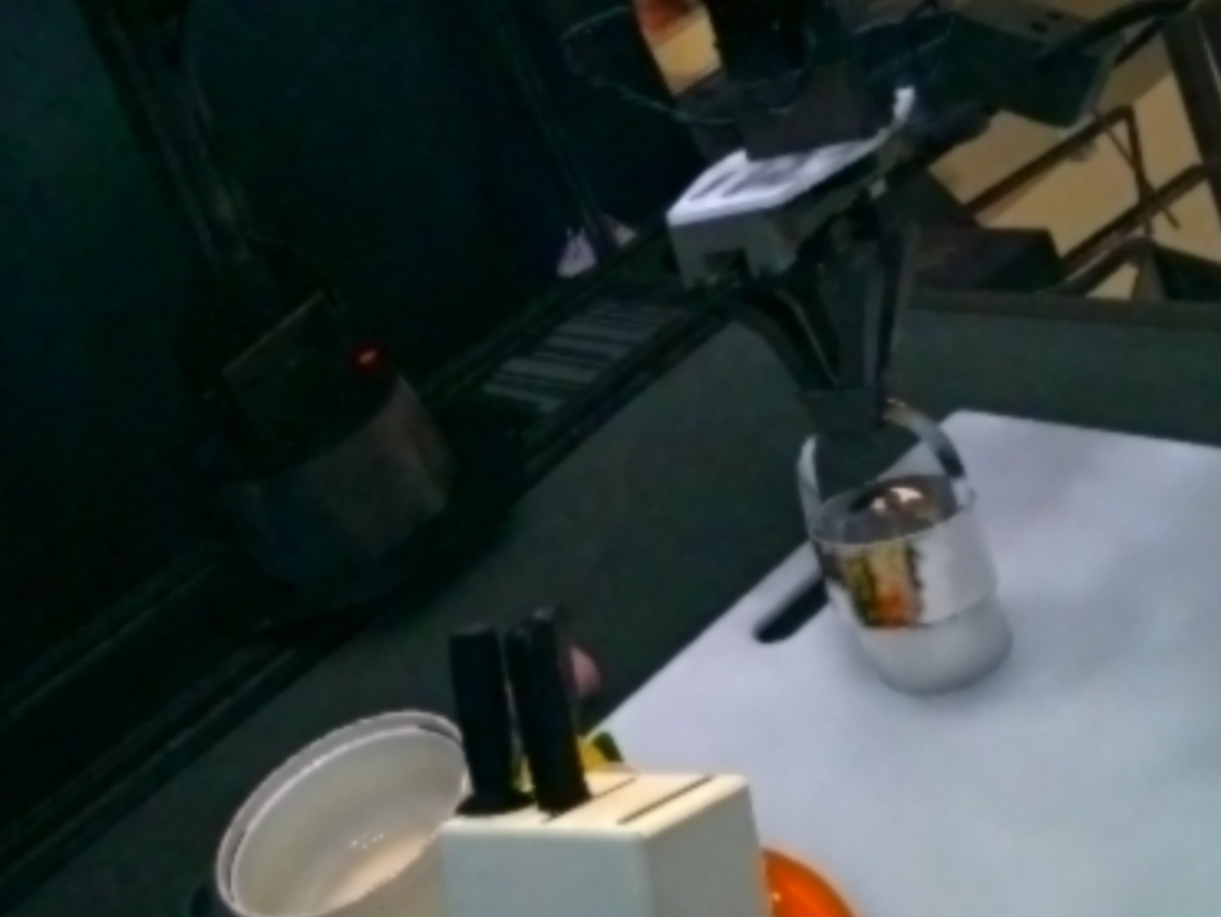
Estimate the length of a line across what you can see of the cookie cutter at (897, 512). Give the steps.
Physical span ≈ 6.6 cm
Edge pixels: (812, 539), (973, 488)
Span in the image = sqrt((973 - 812)^2 + (539 - 488)^2) = 169 px
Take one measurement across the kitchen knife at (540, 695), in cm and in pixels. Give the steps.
Physical span ≈ 5.4 cm
Edge pixels: (524, 618), (566, 810)
Span in the image = sqrt((566 - 524)^2 + (810 - 618)^2) = 197 px
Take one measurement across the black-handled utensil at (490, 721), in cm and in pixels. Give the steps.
Physical span ≈ 5.4 cm
Edge pixels: (486, 623), (495, 814)
Span in the image = sqrt((495 - 486)^2 + (814 - 623)^2) = 191 px
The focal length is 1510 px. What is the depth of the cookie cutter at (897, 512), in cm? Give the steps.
Depth = focal length * physical span / span in the image = 1510 * 6.6 / 169 = 59.0 cm
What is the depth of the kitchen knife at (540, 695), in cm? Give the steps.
Depth = focal length * physical span / span in the image = 1510 * 5.4 / 197 = 41.4 cm
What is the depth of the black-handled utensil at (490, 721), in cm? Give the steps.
Depth = focal length * physical span / span in the image = 1510 * 5.4 / 191 = 42.7 cm
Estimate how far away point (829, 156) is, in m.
0.51
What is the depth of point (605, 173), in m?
1.17
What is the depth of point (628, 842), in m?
0.40
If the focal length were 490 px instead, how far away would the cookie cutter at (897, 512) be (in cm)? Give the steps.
Depth = focal length * physical span / span in the image = 490 * 6.6 / 169 = 19.1 cm
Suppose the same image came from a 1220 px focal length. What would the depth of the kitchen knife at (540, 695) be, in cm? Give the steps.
Depth = focal length * physical span / span in the image = 1220 * 5.4 / 197 = 33.4 cm
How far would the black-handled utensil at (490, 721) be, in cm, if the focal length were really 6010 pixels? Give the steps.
Depth = focal length * physical span / span in the image = 6010 * 5.4 / 191 = 169.9 cm
